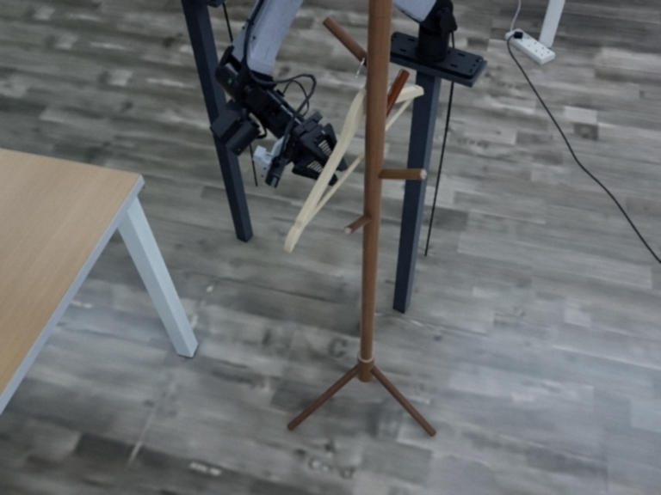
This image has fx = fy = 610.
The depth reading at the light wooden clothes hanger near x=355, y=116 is 0.94 m.
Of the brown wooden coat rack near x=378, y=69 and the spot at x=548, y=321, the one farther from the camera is the spot at x=548, y=321.
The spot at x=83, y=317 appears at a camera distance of 1.99 m.
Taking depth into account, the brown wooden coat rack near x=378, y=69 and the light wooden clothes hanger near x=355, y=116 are 0.09 m apart.
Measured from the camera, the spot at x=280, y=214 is 2.24 m away.
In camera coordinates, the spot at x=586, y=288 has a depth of 2.01 m.
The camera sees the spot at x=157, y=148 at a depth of 2.48 m.
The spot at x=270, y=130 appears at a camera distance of 1.04 m.
